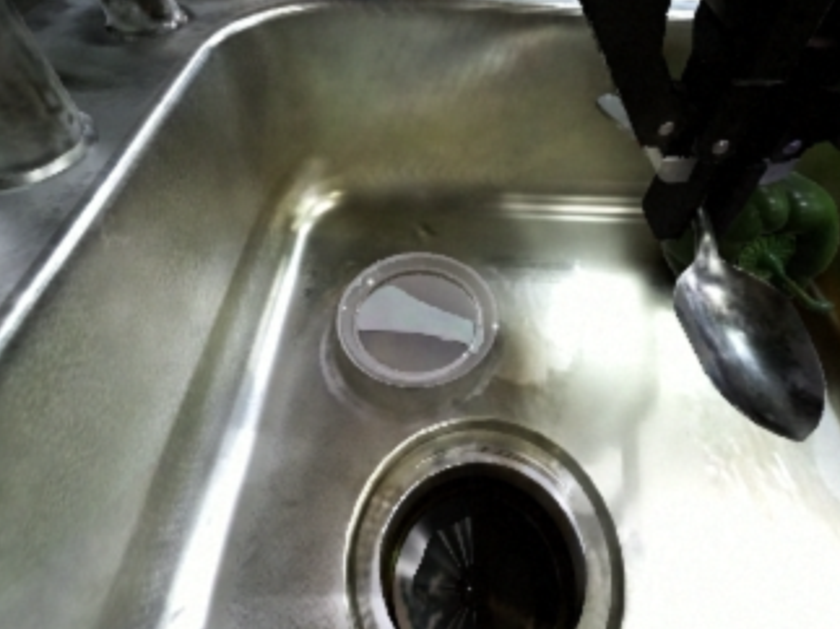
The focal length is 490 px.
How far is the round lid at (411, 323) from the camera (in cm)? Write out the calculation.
Real span ≈ 8.8 cm
Edge pixels: (346, 353), (489, 288)
Span in the image = √((489 - 346)² + (353 - 288)²) = 157 px
Depth = focal length · real span / span in the image = 490 · 8.8 / 157 = 27.5 cm
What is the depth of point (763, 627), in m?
0.195
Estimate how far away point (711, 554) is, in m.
0.211
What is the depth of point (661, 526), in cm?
21.8
